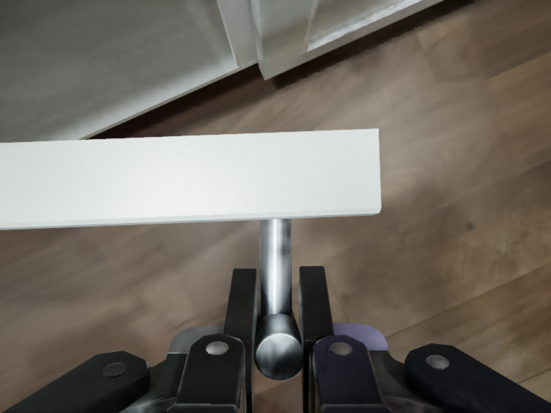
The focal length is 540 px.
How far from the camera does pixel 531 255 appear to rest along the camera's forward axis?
829 mm

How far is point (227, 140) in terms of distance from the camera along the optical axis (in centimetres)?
11.7

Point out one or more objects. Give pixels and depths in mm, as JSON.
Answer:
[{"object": "cabinet door", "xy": [44, 187], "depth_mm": 117}]

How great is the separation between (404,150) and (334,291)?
24.3 centimetres

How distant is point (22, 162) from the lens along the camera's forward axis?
0.383 feet

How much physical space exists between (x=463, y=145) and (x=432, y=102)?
81 mm

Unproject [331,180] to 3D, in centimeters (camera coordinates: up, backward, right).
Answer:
(0.6, -11.7, 1.2)

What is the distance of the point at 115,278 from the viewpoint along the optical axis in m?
0.83

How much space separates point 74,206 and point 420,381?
80 millimetres

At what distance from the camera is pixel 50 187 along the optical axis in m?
0.12

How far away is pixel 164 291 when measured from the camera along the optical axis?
32.61 inches

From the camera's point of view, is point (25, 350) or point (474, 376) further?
point (25, 350)

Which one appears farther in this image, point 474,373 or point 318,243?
point 318,243

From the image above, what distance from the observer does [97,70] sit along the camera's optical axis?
68.3cm

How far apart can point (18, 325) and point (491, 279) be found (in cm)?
73.6

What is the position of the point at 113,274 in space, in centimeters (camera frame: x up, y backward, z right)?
(-10.5, -82.7, -25.0)

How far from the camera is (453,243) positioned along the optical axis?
82.8cm

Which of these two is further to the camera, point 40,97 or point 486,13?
point 486,13
